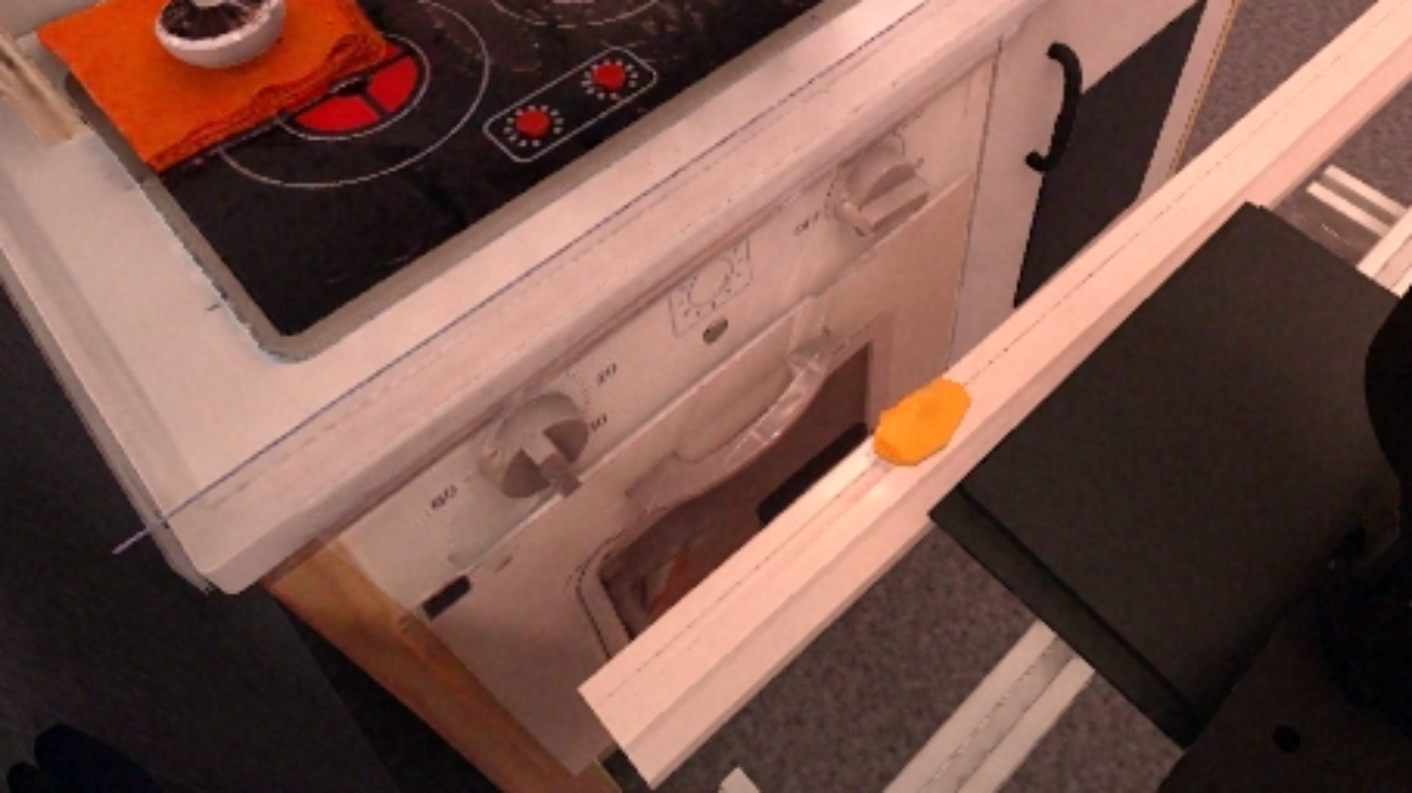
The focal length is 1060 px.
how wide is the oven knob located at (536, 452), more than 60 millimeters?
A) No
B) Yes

A)

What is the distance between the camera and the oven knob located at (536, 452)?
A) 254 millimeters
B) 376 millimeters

B)

